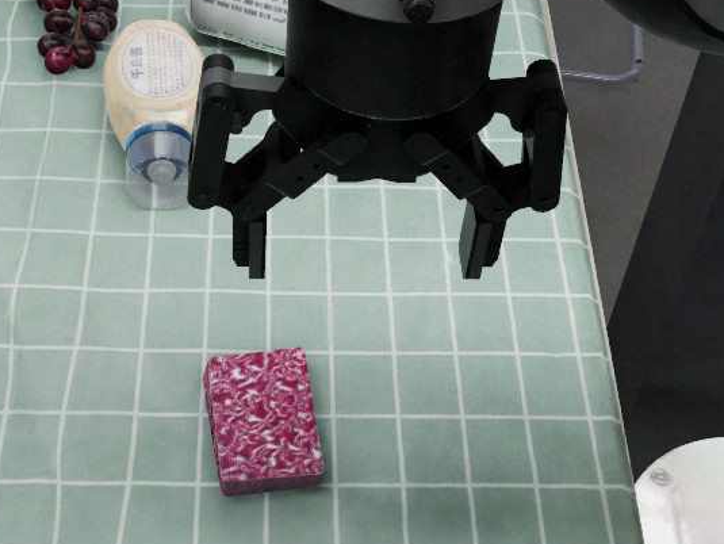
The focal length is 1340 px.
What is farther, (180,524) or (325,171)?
(180,524)

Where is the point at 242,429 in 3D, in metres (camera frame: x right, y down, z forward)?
(-0.068, 0.090, 0.765)

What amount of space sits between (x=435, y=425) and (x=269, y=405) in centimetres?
10.0

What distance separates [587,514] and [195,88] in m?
0.392

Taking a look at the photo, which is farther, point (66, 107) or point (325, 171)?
point (66, 107)

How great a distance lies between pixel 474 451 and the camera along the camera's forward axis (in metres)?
0.785

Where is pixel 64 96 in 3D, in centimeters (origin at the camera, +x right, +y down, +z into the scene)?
(-21.4, -12.6, 95.8)

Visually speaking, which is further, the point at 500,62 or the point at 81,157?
the point at 500,62

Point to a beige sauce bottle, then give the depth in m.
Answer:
(159,94), 0.905 m

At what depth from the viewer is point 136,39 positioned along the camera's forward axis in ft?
3.079

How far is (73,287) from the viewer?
33.25 inches

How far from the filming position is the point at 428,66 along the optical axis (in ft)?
1.476

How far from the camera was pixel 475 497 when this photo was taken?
2.510 ft

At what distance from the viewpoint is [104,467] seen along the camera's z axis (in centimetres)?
75.9

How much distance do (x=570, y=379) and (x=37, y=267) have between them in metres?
0.344

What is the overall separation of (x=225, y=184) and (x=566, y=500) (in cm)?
33.9

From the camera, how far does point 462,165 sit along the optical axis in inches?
20.19

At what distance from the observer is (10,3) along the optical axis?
1.023 m
